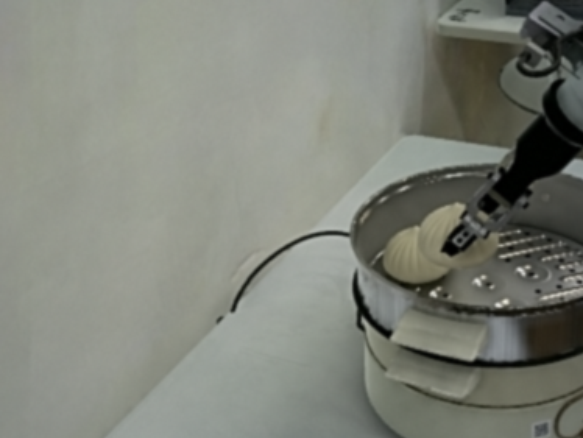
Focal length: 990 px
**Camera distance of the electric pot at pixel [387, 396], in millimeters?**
1109

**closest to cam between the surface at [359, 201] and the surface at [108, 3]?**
surface at [108, 3]

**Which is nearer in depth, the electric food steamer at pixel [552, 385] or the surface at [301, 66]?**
electric food steamer at pixel [552, 385]

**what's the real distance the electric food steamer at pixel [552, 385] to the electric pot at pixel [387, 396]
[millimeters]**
181

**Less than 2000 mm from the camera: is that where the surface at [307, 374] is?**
yep

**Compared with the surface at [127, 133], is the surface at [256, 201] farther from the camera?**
yep

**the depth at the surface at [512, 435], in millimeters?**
1047

